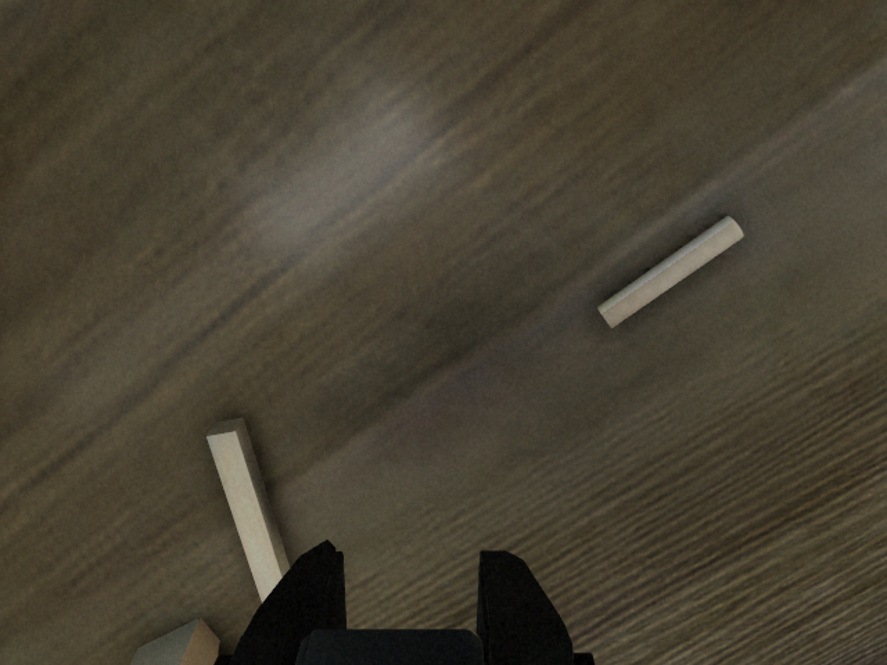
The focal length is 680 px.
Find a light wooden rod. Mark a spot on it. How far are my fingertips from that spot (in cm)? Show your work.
Where the fingertips would meet: pixel (412, 583), depth: about 17.5 cm
Light wooden rod: pixel (660, 283), depth: about 21.0 cm
Ahead = object depth - fingertip depth = 21.0 - 17.5 = 3.5 cm
Right of the fingertips: about 7.5 cm
Down from the fingertips: about -7.9 cm
Straight-line distance = sqrt(ahead^2 + right^2 + down^2) = sqrt(3.5^2 + 7.5^2 + (-7.9)^2) = 11.4 cm
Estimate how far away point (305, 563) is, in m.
0.162
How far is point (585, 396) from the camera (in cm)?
23.1
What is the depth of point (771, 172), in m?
0.207
